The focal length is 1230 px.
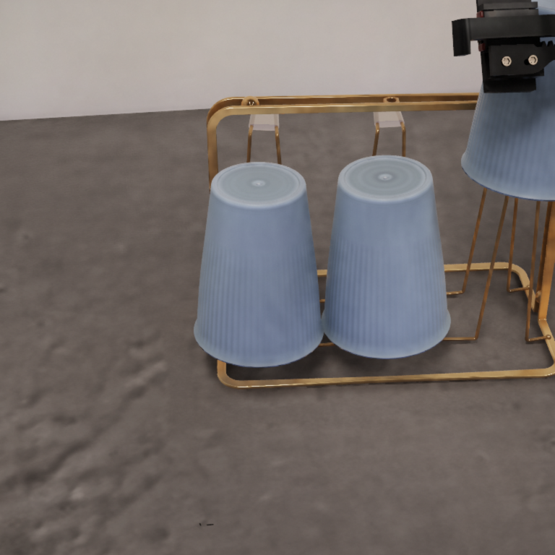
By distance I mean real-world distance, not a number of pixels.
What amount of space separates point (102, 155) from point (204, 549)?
18.44 inches

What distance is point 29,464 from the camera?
29.96 inches

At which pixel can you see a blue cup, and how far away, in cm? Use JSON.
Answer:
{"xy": [380, 285], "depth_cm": 75.4}

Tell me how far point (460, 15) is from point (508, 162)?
451mm

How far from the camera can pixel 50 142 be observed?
1094 millimetres

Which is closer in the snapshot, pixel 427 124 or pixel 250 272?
pixel 250 272

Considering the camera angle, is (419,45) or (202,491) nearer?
(202,491)

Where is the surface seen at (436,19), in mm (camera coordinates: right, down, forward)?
(144, -235, 1120)

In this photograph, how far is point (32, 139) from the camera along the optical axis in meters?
1.098

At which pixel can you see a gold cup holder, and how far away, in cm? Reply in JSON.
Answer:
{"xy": [540, 303], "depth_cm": 86.1}

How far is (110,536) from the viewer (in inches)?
28.02

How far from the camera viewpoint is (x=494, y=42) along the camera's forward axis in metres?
0.617

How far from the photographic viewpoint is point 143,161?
1065mm

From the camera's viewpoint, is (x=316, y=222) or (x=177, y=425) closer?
(x=177, y=425)

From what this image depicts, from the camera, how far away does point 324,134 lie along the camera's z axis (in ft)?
3.620

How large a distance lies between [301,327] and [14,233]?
311 mm

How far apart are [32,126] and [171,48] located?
0.145 meters

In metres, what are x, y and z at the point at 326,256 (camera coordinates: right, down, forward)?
(0.037, -0.016, 0.945)

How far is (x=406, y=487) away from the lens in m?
0.742
